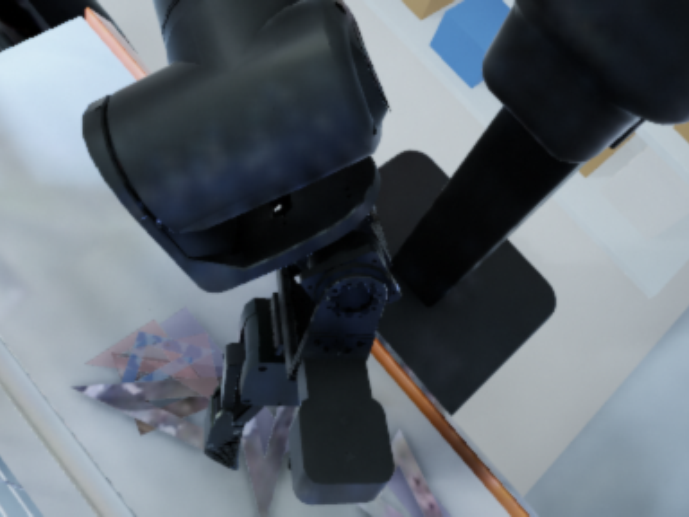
- Tell me the distance from the viewpoint to the pink triangle ruler @ x=174, y=361.
- 57.9 cm.
- In this picture, how far from the camera is the spot at pixel x=298, y=130?
- 27.7 cm.
- farther from camera: the spot at pixel x=112, y=167 or the spot at pixel x=506, y=90?
- The spot at pixel x=506, y=90.
- closer to camera: the spot at pixel x=454, y=395 or the spot at pixel x=207, y=241?
- The spot at pixel x=207, y=241.
- Tell me how far into the scene the spot at pixel x=679, y=458 sits, measured from the camera.
- 126.6 cm.
